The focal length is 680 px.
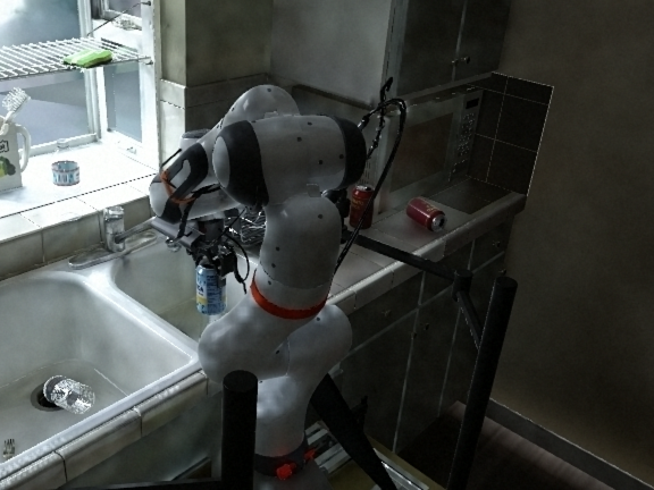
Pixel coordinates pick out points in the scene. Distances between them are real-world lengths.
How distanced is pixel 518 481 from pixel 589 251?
840mm

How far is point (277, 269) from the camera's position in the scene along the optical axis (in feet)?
3.02

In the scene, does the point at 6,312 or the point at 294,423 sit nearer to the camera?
the point at 294,423

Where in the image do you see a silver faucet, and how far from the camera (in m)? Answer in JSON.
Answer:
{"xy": [99, 253], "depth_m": 1.668}

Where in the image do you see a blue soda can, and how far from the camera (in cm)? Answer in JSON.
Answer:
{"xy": [208, 290], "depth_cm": 148.6}

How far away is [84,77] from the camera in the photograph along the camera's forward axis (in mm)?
2026

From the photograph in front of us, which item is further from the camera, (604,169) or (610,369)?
(610,369)

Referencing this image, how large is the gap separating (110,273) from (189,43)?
0.62 meters

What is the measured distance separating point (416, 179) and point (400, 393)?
0.66 m

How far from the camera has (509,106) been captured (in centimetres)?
220.4

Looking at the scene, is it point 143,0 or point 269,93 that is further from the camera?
point 143,0

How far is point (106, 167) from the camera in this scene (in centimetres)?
195.3

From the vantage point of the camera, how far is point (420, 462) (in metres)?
2.41

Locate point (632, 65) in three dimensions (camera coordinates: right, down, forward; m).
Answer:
(0.857, -0.505, 1.934)

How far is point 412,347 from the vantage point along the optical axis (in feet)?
6.74

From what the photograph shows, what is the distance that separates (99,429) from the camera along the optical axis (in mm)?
1161

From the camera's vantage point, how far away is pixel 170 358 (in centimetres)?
141.4

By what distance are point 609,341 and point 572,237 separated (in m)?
0.36

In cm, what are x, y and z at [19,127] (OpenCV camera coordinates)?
(-80.1, -30.6, 175.3)
